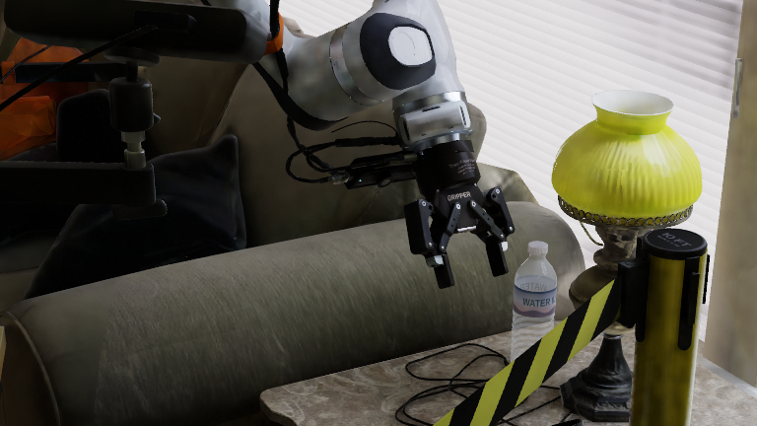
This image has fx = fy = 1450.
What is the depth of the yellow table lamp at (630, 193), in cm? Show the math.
Physical size ≈ 19.1 cm
Edges: (559, 205), (702, 182)
Size in pixels = sqrt((702 - 559)^2 + (205 - 182)^2) = 145 px
Distance from the camera = focal length * physical size / size in pixels = 1450 * 19.1 / 145 = 191.0 cm
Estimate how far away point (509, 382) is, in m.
1.24
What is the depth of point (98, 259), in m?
2.34
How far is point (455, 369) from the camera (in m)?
2.19
